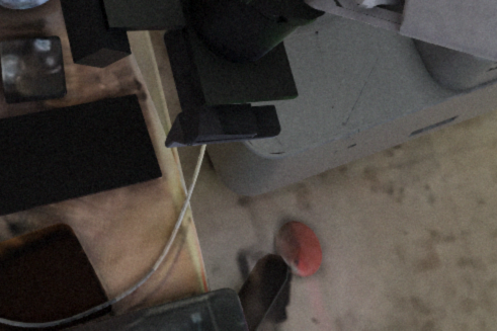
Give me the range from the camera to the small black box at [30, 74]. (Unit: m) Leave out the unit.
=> 0.828
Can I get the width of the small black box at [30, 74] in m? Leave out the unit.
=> 0.046
